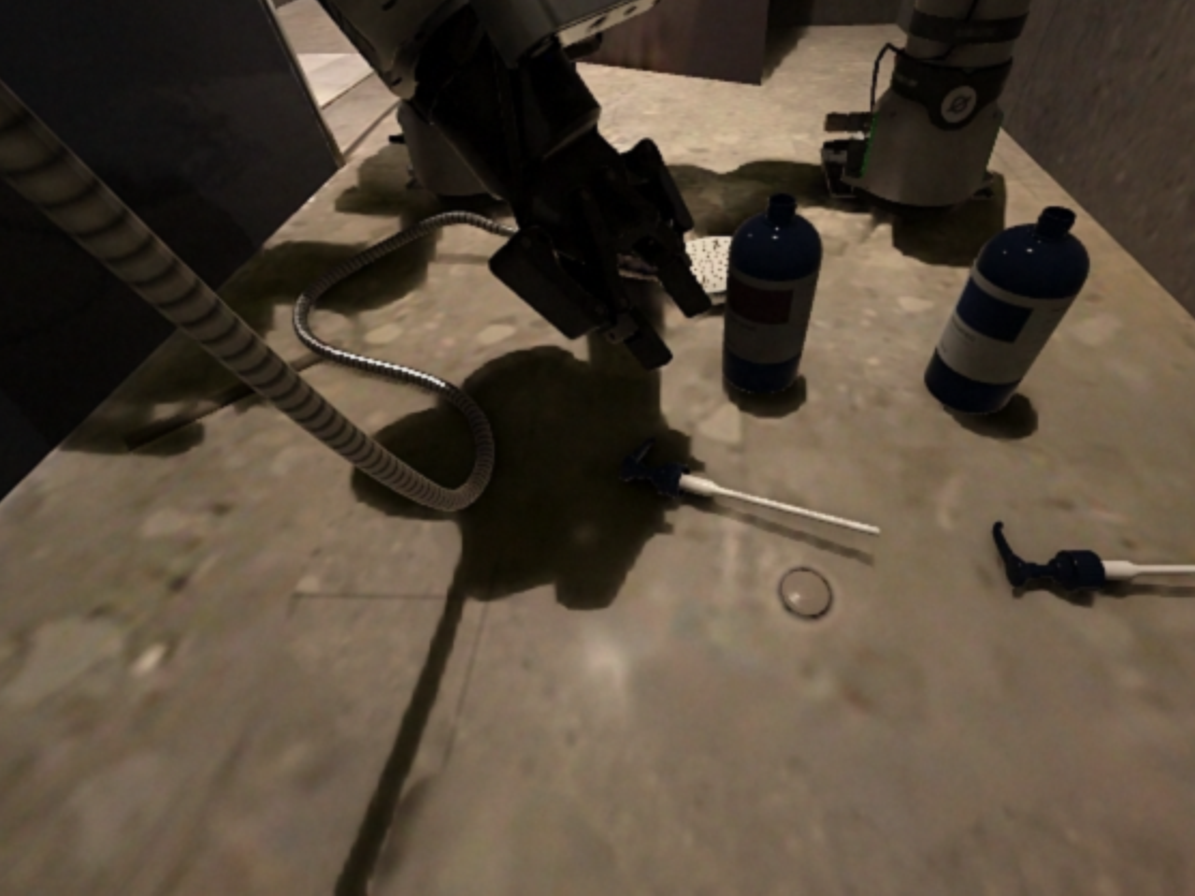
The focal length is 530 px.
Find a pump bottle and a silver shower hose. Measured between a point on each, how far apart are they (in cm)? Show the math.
Pump bottle: pixel (985, 327), depth ~ 39.6 cm
Silver shower hose: pixel (44, 175), depth ~ 11.4 cm
Offset across the image ~ 37.2 cm
Depth offset = 39.6 - 11.4 = 28.2 cm
Distance = sqrt(offset across the image**2 + depth offset**2) = sqrt(37.2**2 + 28.2**2) = 46.7 cm
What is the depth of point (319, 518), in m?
0.40
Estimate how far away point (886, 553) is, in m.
0.37
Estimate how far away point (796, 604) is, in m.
0.35
